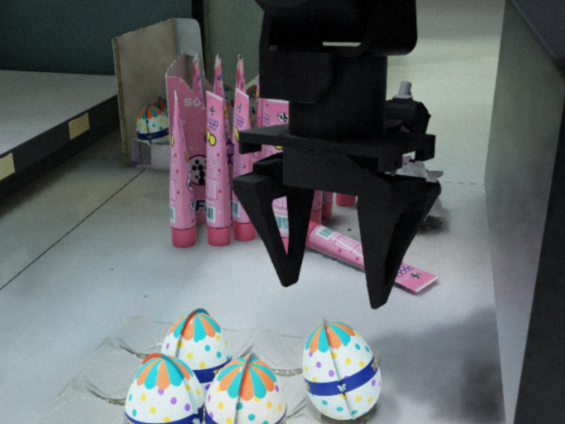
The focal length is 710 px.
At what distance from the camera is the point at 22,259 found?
701 millimetres

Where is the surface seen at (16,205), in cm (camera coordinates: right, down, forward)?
(-30.9, -0.7, 83.6)

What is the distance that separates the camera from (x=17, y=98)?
1038 millimetres

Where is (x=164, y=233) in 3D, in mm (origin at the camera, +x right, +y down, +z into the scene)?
(-126, 23, 760)

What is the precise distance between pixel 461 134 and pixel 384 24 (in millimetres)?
808

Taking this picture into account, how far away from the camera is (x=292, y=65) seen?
1.262 ft

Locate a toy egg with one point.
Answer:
(342, 361)

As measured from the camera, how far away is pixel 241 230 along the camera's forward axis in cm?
73.4

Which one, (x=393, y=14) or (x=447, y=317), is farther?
(x=447, y=317)

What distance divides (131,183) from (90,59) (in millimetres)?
414

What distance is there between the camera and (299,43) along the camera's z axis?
423 mm

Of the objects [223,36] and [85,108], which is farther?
[223,36]

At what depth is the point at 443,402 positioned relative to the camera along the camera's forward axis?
0.486m

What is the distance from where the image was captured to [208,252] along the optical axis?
715 millimetres

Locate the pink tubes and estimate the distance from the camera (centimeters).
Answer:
[214, 171], 69.6 centimeters

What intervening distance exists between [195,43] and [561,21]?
0.715m

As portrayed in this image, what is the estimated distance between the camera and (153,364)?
1.348 feet

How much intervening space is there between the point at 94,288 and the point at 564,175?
450 mm

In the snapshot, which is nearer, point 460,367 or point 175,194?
point 460,367

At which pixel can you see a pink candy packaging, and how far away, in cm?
(187,210), 70.9 cm
